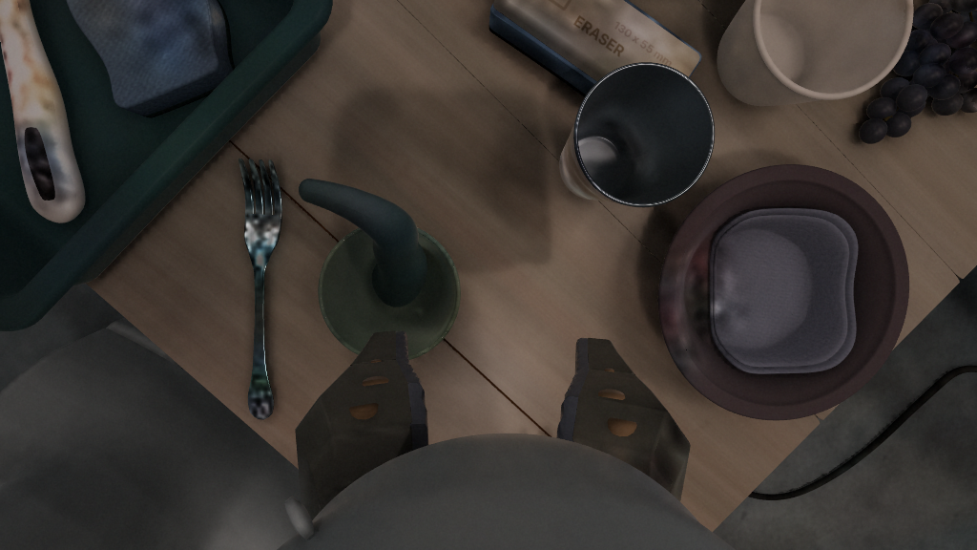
Q1. Is the gripper to the left of the metal cup @ x=631, y=146 in the image?
A1. yes

Q2. In this wrist-cam shot, should you move up or down to point straight at the brush @ x=32, y=123?
A2. up

Q3. Give the distance from the end effector fingertips to the silver fork @ x=262, y=402. In millimeters, please. Digits only.
A3. 225

Q4. For the fingers to point straight at the curved tapered toy @ x=391, y=243, how much horizontal and vertical travel is needed? In millimeters, please.
A4. 47 to the left / 45 up

Q5. How far does the TCP still need to travel forward to reach the level of the brush @ x=32, y=123? In millimeters, please. Digits only.
A5. 136

